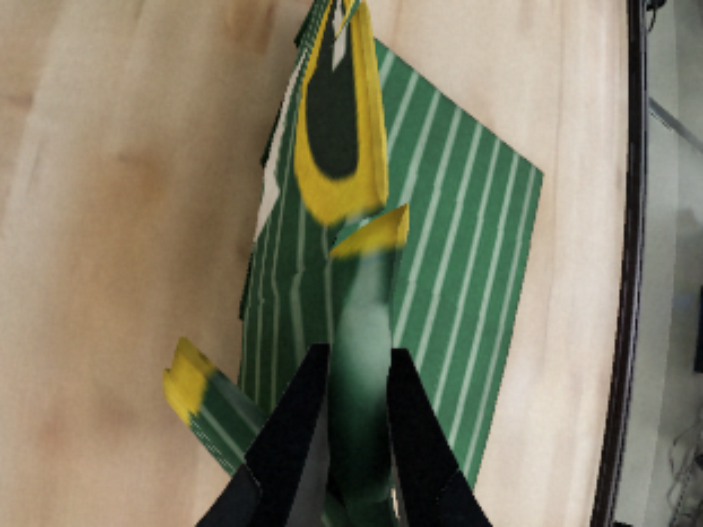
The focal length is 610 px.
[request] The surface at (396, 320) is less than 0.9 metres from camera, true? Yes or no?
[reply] yes
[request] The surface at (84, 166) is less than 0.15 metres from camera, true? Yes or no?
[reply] no
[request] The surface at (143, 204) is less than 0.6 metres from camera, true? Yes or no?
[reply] yes
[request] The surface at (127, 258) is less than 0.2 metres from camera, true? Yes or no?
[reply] no
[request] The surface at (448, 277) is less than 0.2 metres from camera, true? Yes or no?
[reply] no
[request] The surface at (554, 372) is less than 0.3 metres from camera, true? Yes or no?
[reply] no
